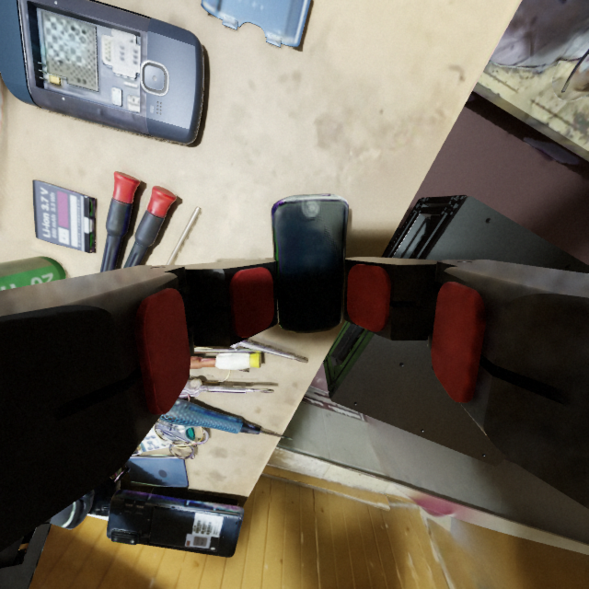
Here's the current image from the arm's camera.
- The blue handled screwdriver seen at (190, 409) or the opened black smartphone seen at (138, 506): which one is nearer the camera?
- The blue handled screwdriver.
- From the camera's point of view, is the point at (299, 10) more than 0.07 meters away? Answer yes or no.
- Yes.
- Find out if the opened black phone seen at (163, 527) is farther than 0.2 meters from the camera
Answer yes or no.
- Yes.
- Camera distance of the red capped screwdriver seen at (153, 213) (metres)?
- Around 0.17 meters.
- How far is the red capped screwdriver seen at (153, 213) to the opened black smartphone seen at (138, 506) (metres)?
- Around 0.31 meters.
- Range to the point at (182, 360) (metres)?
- Around 0.08 meters.
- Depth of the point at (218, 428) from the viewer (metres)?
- Around 0.23 meters.
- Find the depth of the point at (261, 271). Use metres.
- Around 0.13 meters.
